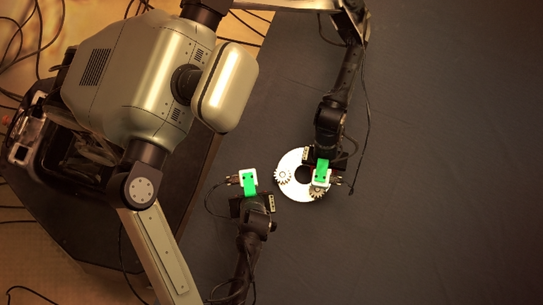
### depth from camera for pixel <121, 87>
[m] Roughly is fine.
4.1 m

### What's the z-distance of pixel <349, 252> from the camera (m)? Roughly is fine.
4.5 m

### Quick check: how far is pixel <83, 224> from pixel <538, 59> (m)? Roughly is fine.
1.4 m

### How far from the camera would you say pixel <409, 121> is (m)? Roughly is fine.
4.5 m

### Looking at this photo, is pixel <538, 59> farther from the camera than pixel <250, 37>? (Y/N)
N

